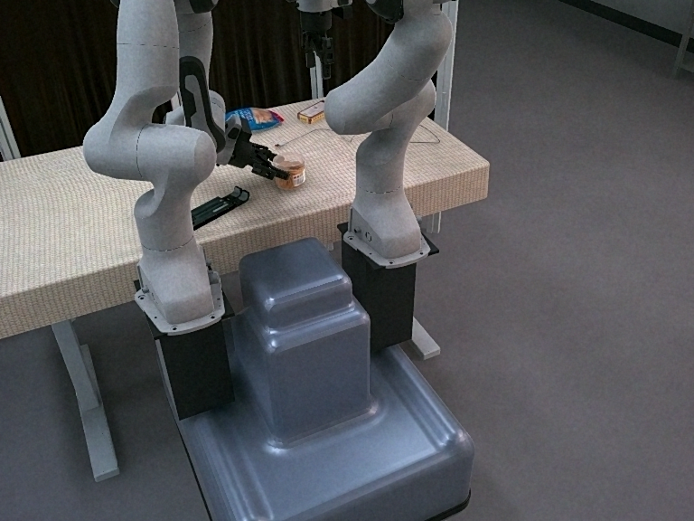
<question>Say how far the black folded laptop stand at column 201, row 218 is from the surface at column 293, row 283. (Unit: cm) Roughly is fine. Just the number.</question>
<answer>38</answer>
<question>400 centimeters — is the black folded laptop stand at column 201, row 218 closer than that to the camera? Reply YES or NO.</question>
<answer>YES</answer>
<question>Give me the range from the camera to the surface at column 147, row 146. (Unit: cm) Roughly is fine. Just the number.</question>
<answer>124</answer>
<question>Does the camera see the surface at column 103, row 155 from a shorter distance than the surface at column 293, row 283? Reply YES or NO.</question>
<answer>YES</answer>
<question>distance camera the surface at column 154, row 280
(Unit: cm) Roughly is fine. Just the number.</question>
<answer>138</answer>
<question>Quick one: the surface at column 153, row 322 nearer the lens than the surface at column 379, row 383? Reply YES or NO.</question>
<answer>YES</answer>
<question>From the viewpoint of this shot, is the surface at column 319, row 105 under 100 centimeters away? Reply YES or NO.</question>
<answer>NO</answer>
